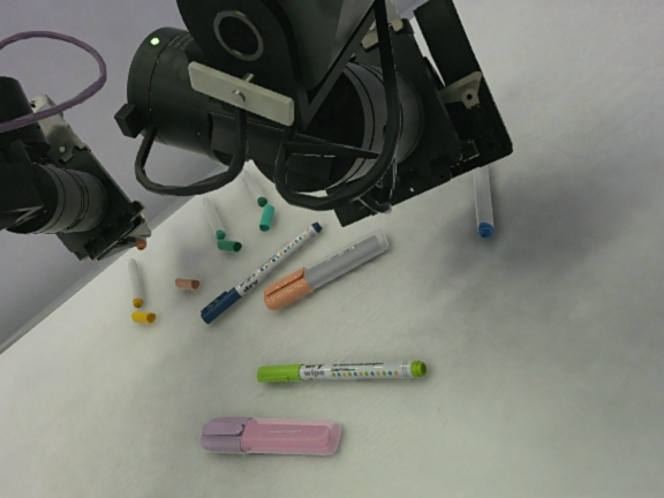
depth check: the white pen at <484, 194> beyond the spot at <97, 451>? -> No
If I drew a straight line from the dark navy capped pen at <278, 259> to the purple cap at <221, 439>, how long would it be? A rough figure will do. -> A straight line from the dark navy capped pen at <278, 259> to the purple cap at <221, 439> would be 19 cm long.
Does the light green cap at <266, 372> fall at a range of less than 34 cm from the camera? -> No
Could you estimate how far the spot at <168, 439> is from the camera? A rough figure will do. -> Along the camera's viewing axis, the spot at <168, 439> is 49 cm out.
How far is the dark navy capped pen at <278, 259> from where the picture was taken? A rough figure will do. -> In camera coordinates, the dark navy capped pen at <278, 259> has a depth of 56 cm.
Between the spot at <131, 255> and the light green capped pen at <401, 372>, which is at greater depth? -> Comparing the spot at <131, 255> with the light green capped pen at <401, 372>, the object at greater depth is the spot at <131, 255>.
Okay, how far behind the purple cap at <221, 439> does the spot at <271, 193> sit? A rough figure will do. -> The spot at <271, 193> is farther from the camera than the purple cap at <221, 439> by 24 cm.
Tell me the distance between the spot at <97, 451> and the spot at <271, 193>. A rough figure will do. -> The real-world distance between the spot at <97, 451> and the spot at <271, 193> is approximately 32 cm.
